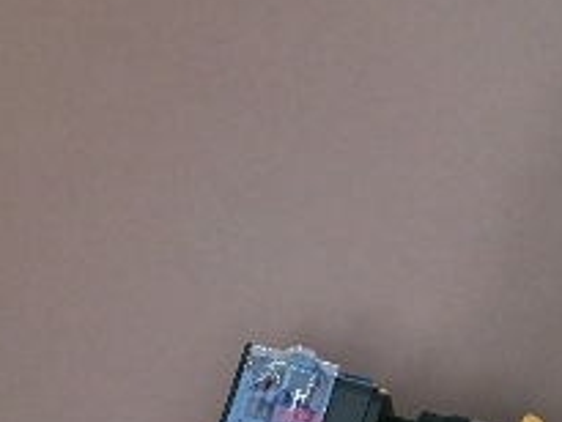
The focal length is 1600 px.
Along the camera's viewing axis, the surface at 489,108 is 46.9cm out.
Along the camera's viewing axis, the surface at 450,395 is 43.2cm out.
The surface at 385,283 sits 44.8cm from the camera.
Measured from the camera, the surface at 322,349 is 44.1cm away.
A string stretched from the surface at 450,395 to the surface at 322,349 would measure 3.8cm.
